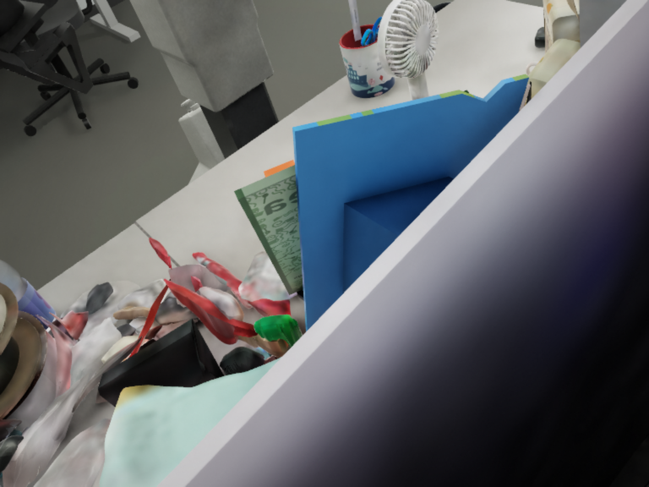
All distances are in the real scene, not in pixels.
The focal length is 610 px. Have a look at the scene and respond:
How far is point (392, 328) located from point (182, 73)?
983 mm

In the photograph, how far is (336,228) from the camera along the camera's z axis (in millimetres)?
539

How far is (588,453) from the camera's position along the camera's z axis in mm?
1015

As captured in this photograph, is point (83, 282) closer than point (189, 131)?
Yes

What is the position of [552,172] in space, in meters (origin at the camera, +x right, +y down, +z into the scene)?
(0.195, -0.061, 0.523)

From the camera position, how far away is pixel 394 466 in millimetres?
561

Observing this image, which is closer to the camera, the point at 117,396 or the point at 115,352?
the point at 117,396

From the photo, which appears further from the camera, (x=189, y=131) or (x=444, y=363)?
(x=189, y=131)

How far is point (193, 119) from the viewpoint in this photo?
1.574 m

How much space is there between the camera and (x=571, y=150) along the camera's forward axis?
1.737 feet

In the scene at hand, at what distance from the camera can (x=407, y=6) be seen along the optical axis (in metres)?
0.800

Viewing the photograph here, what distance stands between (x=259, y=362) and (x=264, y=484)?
0.227 m

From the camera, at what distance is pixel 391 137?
47.8 cm

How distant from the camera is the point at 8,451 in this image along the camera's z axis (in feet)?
1.991

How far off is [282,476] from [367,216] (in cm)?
20.9

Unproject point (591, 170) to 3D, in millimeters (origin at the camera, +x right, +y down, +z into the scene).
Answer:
(251, -68, 573)

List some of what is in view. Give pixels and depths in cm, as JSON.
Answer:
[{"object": "red wrapper", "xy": [203, 308], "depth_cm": 71.9}]

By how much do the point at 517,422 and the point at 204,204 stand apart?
56.3cm
